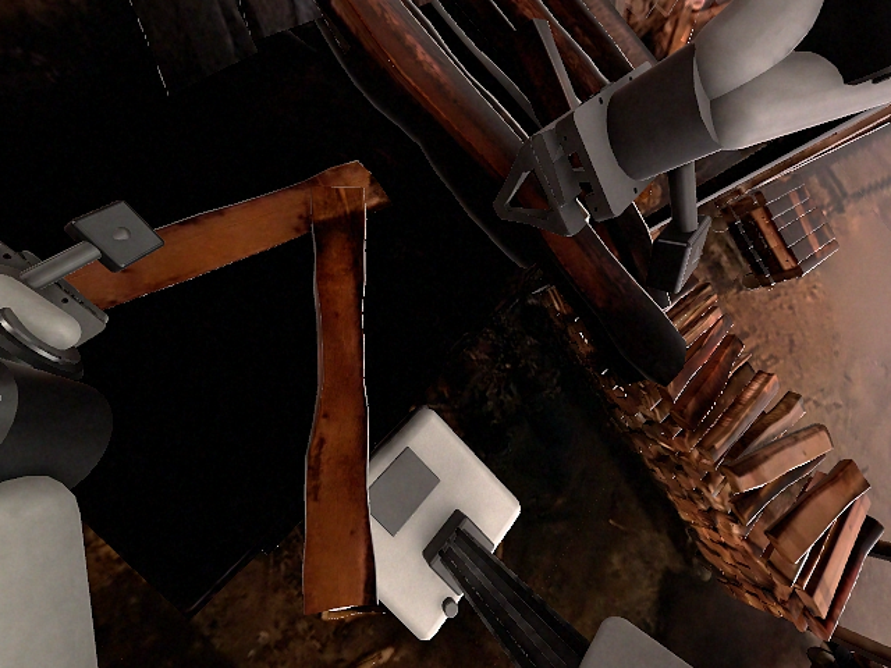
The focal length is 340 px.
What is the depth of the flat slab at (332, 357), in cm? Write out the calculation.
Physical span ~ 44.5 cm
Opposite edges: (327, 186), (341, 609)
Span in the image = sqrt((341 - 327)**2 + (609 - 186)**2) = 423 px
Distance from the camera = focal length * physical span / span in the image = 340 * 44.5 / 423 = 35.8 cm
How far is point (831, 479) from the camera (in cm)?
116.7
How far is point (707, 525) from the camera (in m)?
1.232
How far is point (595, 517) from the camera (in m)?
1.409
